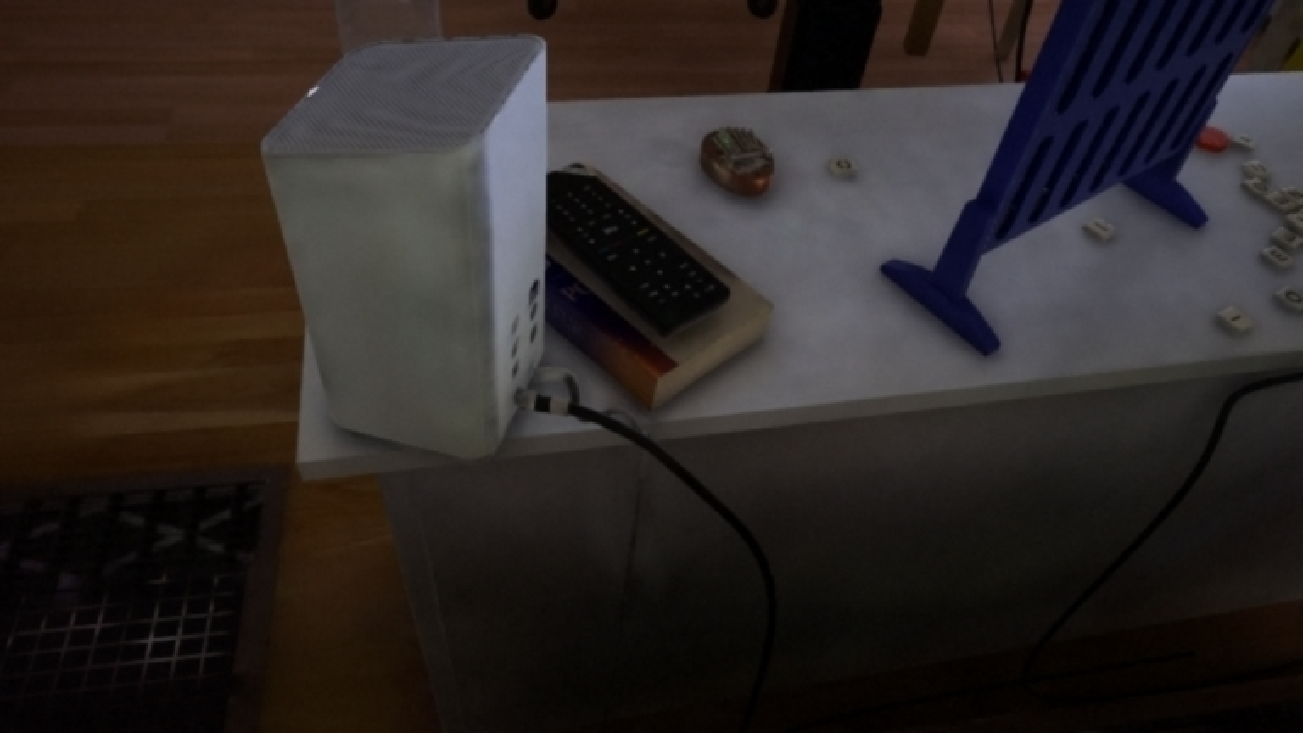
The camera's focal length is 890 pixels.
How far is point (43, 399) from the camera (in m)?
1.266
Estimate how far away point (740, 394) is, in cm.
55.9
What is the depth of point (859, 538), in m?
0.727
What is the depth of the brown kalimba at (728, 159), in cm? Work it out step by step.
Real span ≈ 6.1 cm
Edges: (699, 155), (775, 166)
Span in the image = sqrt((775 - 699)^2 + (166 - 155)^2) = 77 px
Depth = focal length * real span / span in the image = 890 * 6.1 / 77 = 70.5 cm
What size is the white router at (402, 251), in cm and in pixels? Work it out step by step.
Real span ≈ 21.4 cm
Edges: (402, 40), (402, 449)
Span in the image = 449 - 40 = 409 px
